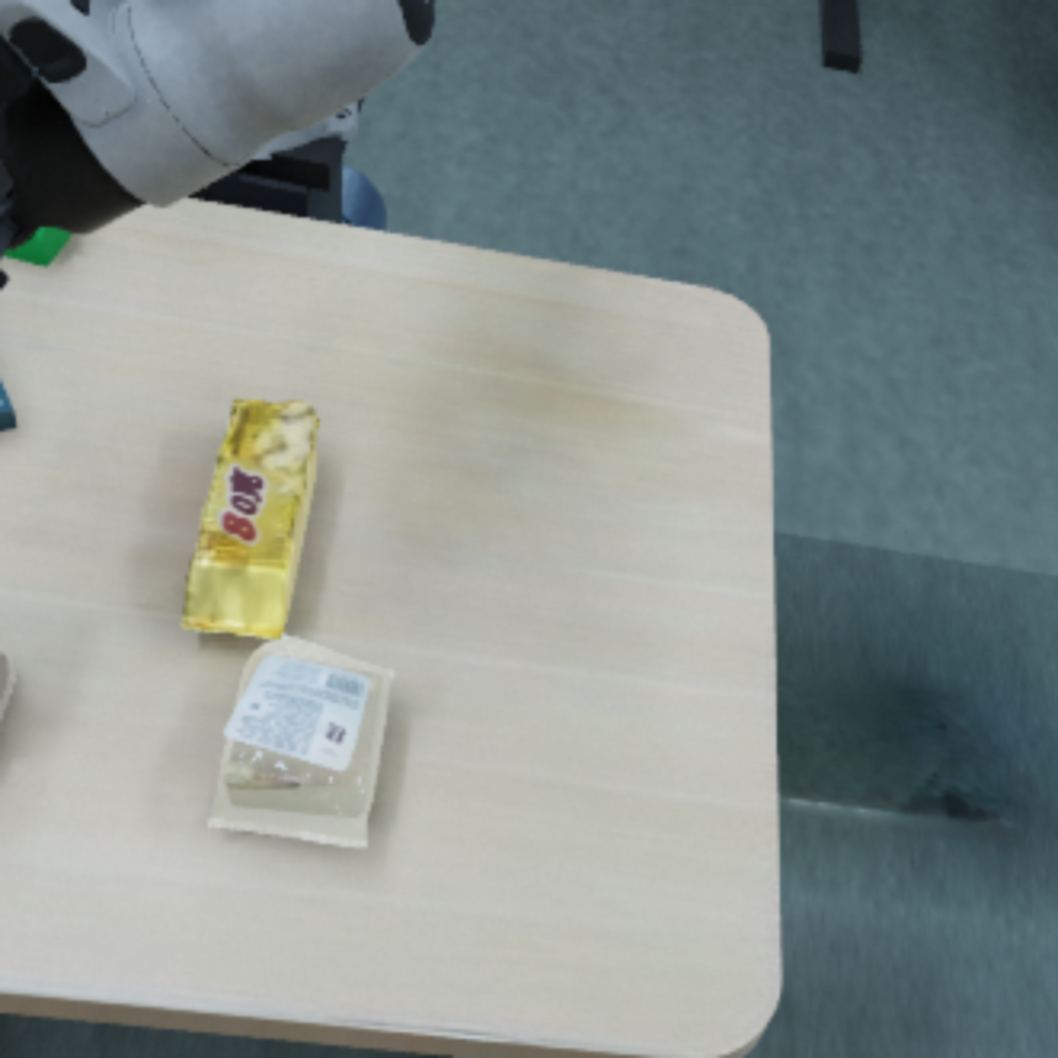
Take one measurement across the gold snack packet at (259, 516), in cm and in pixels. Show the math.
Actual size ≈ 6.2 cm
Opposite edges: (205, 506), (306, 526)
Size in pixels = √((306 − 205)² + (526 − 506)²) = 103 px
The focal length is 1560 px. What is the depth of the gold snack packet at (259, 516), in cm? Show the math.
Distance from the camera = focal length × actual size / size in pixels = 1560 × 6.2 / 103 = 93.9 cm
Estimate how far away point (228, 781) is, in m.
0.858
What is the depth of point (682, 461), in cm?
115.3
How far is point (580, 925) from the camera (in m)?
0.893
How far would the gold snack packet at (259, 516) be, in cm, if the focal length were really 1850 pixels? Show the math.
Distance from the camera = focal length × actual size / size in pixels = 1850 × 6.2 / 103 = 111.4 cm
